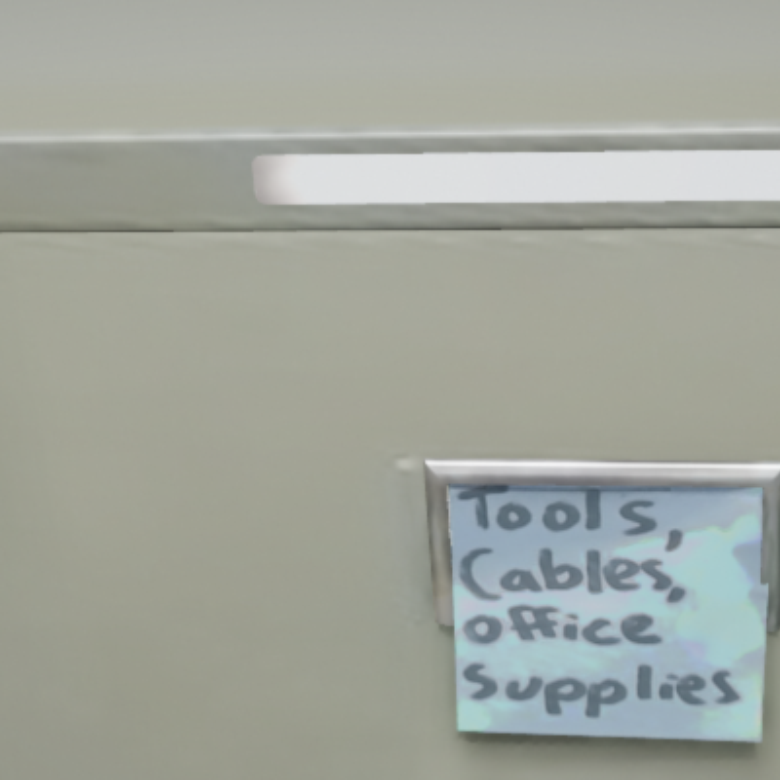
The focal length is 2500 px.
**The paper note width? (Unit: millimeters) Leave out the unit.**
76

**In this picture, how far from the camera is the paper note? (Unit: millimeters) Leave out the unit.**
612

